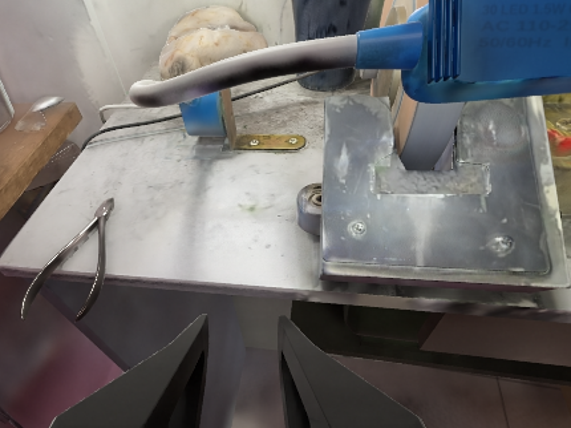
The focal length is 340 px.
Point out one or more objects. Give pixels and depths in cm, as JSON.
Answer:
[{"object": "metal nippers", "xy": [41, 279], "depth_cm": 19.6}, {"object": "blue gooseneck lamp", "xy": [202, 116], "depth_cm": 27.2}]

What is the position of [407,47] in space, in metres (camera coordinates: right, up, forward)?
(0.034, 0.047, 0.106)

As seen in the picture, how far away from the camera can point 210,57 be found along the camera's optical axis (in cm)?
34.9

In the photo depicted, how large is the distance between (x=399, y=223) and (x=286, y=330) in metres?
0.091

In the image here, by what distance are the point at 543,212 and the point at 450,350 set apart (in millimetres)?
163

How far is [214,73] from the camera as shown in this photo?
0.116 meters

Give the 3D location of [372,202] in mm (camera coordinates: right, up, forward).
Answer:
(44, 5, 183)

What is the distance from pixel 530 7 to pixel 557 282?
0.398 feet

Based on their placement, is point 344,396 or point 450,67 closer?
point 344,396

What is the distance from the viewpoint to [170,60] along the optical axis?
334 millimetres

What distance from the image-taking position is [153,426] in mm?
63

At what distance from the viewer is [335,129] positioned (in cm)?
19.8

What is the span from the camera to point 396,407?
70 millimetres

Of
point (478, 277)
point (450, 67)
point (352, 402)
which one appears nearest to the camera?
point (352, 402)

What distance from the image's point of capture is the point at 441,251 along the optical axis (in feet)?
0.567

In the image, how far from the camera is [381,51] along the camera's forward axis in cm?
10.7

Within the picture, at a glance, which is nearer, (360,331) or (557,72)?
(557,72)

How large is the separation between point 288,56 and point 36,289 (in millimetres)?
200
